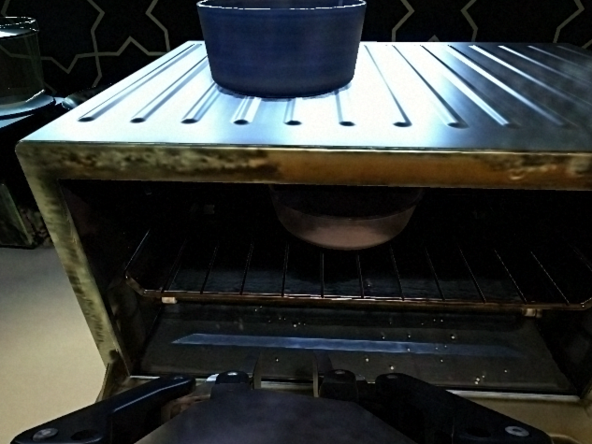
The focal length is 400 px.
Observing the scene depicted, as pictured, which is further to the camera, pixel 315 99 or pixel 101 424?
pixel 315 99

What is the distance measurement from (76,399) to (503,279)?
41.0 cm

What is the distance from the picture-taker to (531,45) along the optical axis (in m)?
0.407

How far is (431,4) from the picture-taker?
0.523m

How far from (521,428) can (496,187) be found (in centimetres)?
12.0

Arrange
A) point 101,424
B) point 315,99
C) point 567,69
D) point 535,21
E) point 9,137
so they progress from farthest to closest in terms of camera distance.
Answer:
point 535,21 > point 9,137 > point 567,69 > point 315,99 > point 101,424

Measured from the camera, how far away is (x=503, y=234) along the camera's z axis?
39.3 centimetres

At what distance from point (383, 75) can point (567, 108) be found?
0.406 feet

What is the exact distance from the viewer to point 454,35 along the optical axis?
1.773 feet

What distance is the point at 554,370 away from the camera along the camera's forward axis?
0.293 m

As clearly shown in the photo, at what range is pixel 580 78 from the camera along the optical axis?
0.285 meters

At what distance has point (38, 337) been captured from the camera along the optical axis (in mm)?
416

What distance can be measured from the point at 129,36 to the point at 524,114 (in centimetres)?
54.7

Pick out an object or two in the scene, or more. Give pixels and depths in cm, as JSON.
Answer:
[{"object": "oven rack", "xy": [337, 299], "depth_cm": 24.8}, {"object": "blue bowl", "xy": [244, 60], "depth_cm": 23.0}]

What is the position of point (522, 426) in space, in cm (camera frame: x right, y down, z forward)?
(5.9, 5.3, 10.3)

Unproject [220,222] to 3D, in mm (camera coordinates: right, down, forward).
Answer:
(-89, 1, 463)

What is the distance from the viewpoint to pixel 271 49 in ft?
0.728
